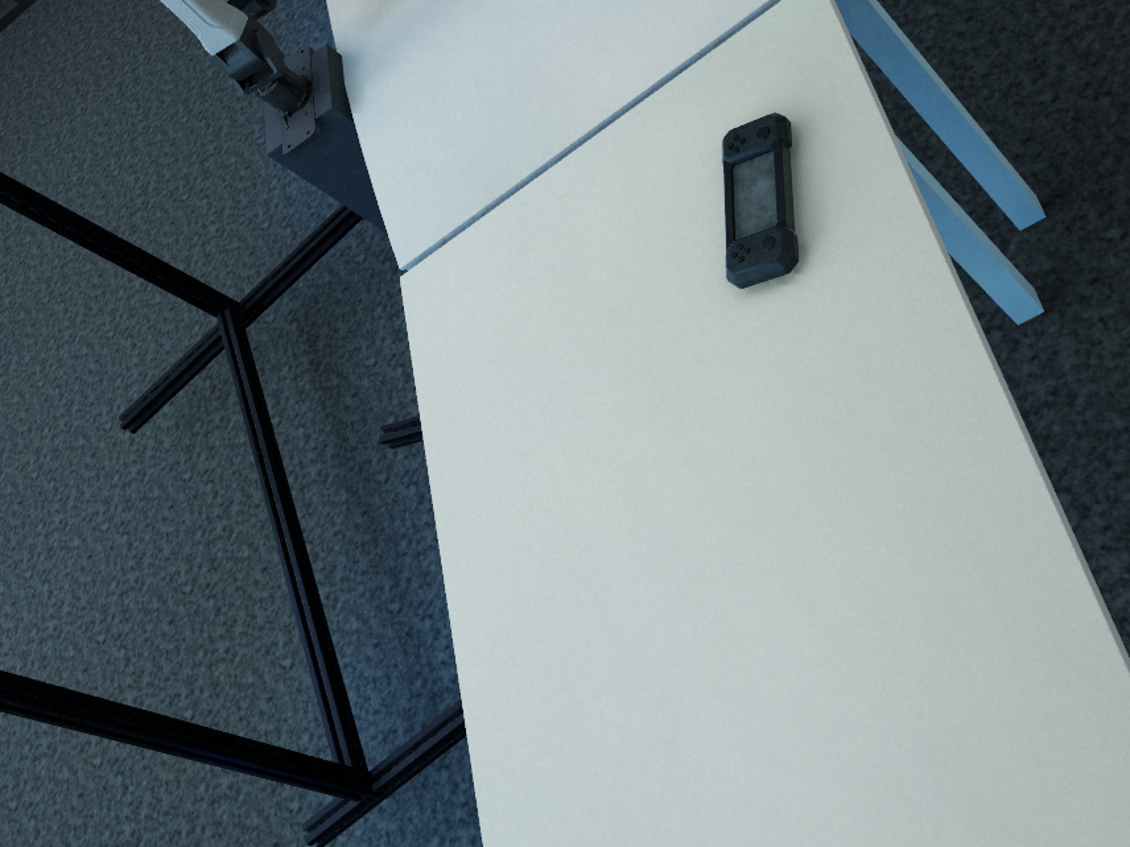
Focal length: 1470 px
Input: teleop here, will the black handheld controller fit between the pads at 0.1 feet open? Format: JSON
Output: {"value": false}
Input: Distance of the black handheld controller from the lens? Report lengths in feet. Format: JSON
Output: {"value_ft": 5.3}
